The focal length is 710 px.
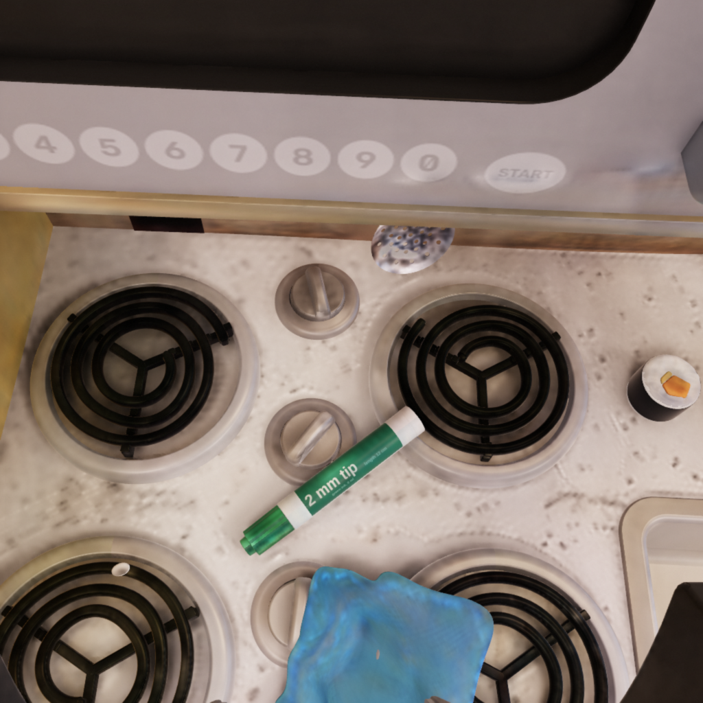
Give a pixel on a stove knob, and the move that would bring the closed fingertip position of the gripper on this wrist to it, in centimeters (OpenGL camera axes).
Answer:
[305, 445], offset (-2.1, 2.4, -24.8)

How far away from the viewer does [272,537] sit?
0.377 meters

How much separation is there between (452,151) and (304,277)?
280 millimetres

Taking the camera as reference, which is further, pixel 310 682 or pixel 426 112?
pixel 310 682

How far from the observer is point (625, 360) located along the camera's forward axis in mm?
448

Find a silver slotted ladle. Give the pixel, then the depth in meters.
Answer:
(439, 250), 0.413 meters

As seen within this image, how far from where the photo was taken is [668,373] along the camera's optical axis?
1.354ft

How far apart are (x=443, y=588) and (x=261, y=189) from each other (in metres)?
0.252

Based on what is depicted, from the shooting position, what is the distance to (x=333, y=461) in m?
0.392

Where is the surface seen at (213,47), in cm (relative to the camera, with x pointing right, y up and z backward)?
(-3.1, 6.8, -15.8)

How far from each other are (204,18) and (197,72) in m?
0.014

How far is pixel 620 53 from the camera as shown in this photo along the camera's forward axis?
5.93 inches

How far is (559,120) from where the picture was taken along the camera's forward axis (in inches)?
6.56

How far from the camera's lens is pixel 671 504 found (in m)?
0.406

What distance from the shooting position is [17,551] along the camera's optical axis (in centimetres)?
38.4

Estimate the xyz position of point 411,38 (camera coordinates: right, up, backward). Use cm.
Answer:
(1.3, 6.8, -15.5)

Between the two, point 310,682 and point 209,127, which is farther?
point 310,682

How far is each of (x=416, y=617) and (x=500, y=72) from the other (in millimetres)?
275

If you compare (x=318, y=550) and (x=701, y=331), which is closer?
(x=318, y=550)
